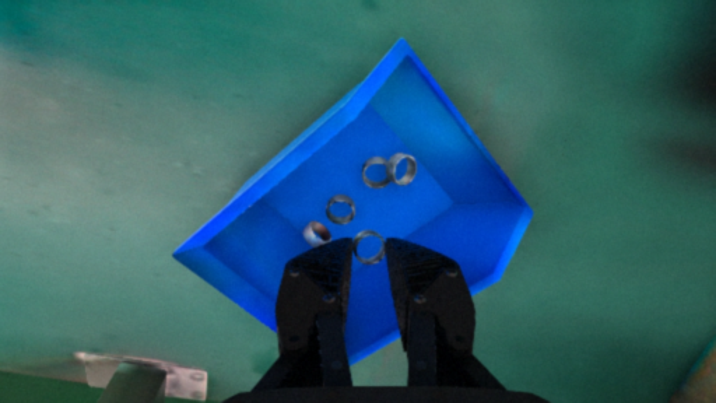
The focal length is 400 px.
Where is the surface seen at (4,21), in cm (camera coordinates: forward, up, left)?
(20.0, 9.0, 17.7)

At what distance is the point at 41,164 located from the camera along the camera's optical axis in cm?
23.9

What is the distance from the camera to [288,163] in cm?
16.6

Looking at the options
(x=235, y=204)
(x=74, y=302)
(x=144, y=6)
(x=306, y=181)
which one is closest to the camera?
(x=235, y=204)

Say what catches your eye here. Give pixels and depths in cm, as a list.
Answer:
- metal ring [376, 259]: 21.8 cm

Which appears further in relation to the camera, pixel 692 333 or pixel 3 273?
pixel 692 333

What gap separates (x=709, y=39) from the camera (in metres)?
0.21

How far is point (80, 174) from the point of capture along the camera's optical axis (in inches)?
9.53

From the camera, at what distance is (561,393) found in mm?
350

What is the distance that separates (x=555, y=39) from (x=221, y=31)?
172mm

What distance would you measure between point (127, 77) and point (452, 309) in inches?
7.94

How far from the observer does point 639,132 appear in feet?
0.75

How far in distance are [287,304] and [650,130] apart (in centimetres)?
22.5

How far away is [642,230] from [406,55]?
0.21m

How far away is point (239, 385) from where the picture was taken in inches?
13.49

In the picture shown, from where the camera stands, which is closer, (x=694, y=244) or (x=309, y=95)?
(x=309, y=95)

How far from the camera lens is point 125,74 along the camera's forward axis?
0.21 m

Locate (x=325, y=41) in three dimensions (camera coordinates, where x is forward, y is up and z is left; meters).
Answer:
(0.205, 0.082, 0.017)
